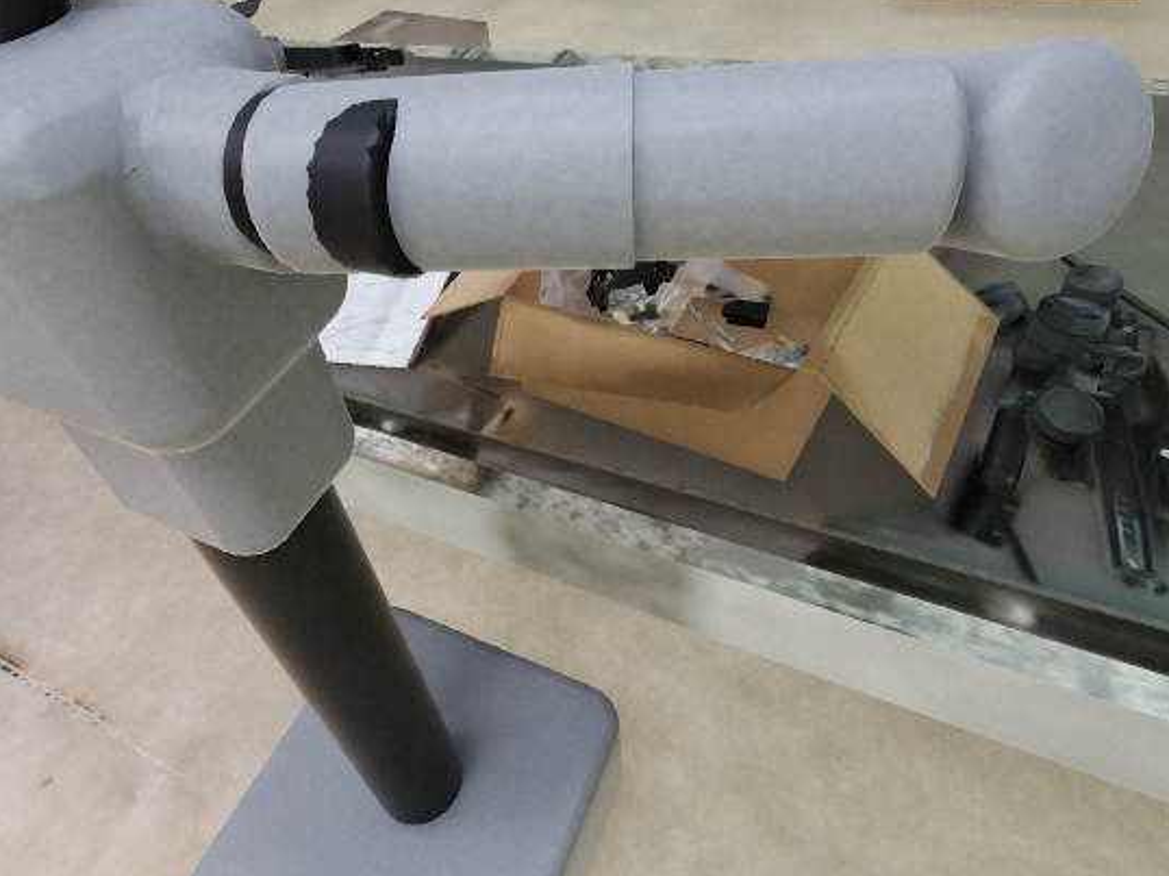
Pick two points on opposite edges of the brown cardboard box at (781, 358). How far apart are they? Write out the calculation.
Physical span ≈ 43.8 cm
Edge pixels: (497, 330), (977, 378)
Span in pixels = √((977 − 497)² + (378 − 330)²) = 482 px
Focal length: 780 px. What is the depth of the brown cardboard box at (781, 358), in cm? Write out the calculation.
Depth = focal length × physical span ÷ span in pixels = 780 × 43.8 ÷ 482 = 70.9 cm
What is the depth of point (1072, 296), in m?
0.756
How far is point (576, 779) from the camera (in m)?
1.108
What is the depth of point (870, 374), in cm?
64.5
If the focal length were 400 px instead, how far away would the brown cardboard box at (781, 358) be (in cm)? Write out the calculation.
Depth = focal length × physical span ÷ span in pixels = 400 × 43.8 ÷ 482 = 36.3 cm
